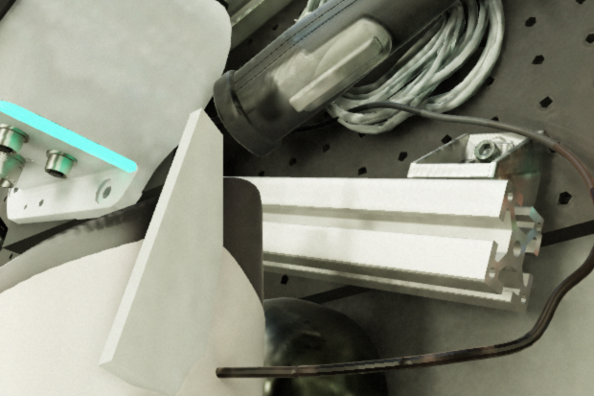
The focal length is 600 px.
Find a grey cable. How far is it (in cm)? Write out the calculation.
Location: (444, 44)
Endpoints: (360, 132), (503, 17)
Size in the image = sqrt((503 - 360)^2 + (132 - 17)^2) = 184 px
Physical size: about 9.2 cm
Distance = focal length * physical size / size in the image = 600 * 9.2 / 184 = 30.0 cm
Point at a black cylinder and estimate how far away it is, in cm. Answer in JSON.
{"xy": [302, 56], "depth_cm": 30.2}
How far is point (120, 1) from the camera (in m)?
0.315
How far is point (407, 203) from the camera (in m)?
0.241
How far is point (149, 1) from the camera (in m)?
0.328
